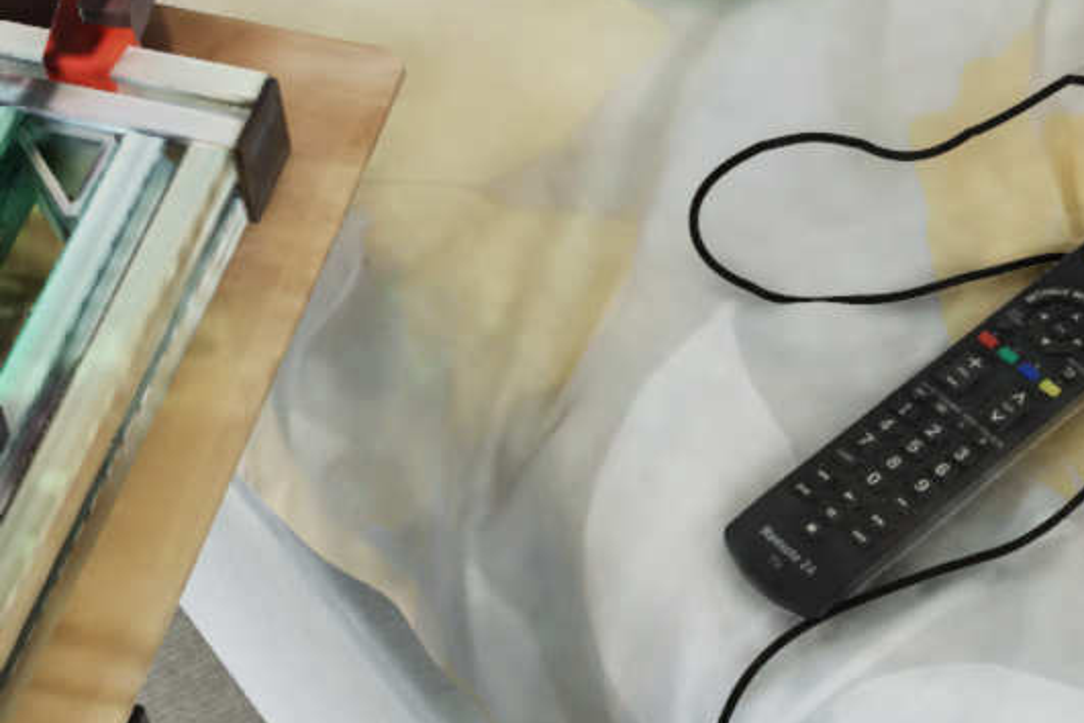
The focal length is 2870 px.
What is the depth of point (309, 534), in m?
1.20
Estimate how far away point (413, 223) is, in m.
1.16
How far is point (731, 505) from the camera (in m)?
1.07
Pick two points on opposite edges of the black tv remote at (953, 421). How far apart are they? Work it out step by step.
Real span ≈ 5.2 cm
Endpoints: (915, 373), (996, 475)
Span in the image = sqrt((996 - 915)^2 + (475 - 373)^2) = 130 px
